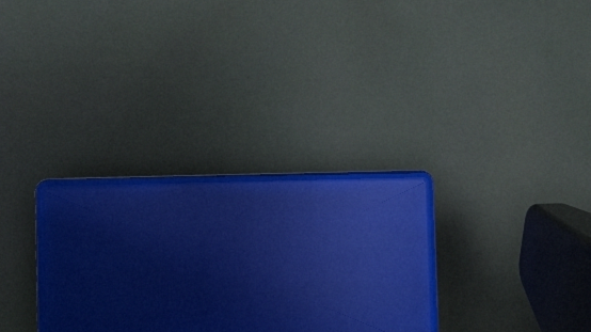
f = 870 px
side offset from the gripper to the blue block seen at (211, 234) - left: 0.4 cm
